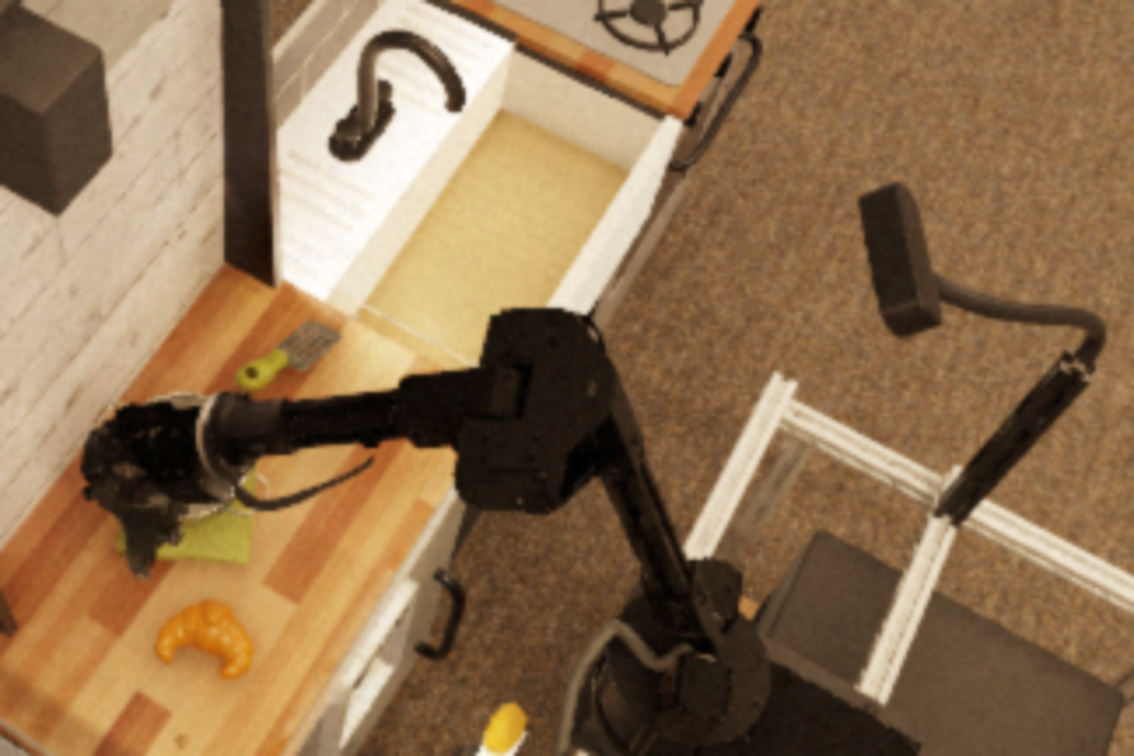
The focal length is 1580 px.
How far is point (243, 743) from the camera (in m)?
1.03
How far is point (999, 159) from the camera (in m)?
2.03
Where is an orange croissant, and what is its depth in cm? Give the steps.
Pixel: (204, 617)
Edge pixels: (165, 625), (255, 647)
Size in pixels = √((255 − 165)² + (647 − 625)²) = 93 px
True size ≈ 6.2 cm
Depth = focal length × true size ÷ size in pixels = 1580 × 6.2 ÷ 93 = 105.3 cm
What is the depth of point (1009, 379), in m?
1.84
